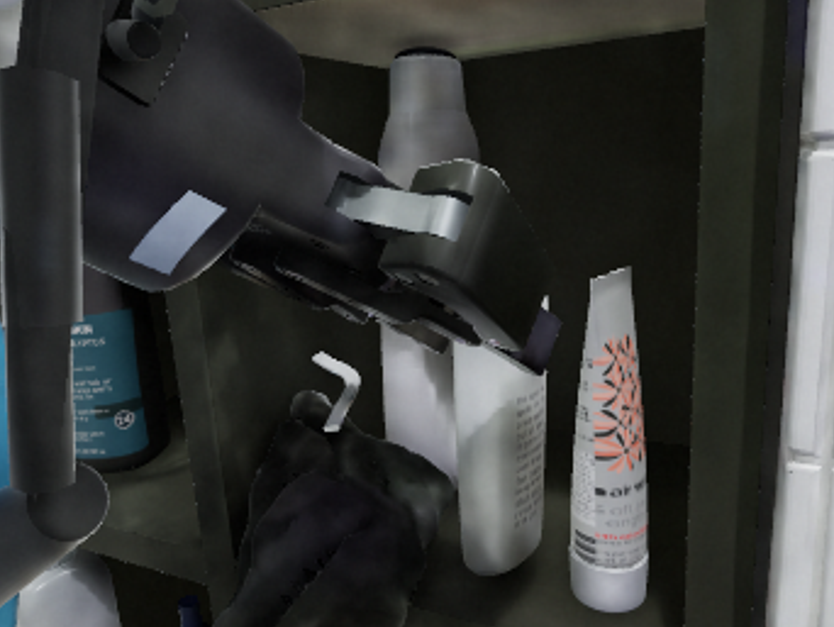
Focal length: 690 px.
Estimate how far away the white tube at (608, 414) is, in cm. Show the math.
Physical size ≈ 11.0 cm
Opposite edges: (608, 273), (608, 567)
Size in the image = 567 - 273 = 294 px
Distance = focal length * physical size / size in the image = 690 * 11.0 / 294 = 25.8 cm
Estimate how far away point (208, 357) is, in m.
0.299
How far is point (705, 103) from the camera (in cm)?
18.9
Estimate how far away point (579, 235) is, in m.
0.405
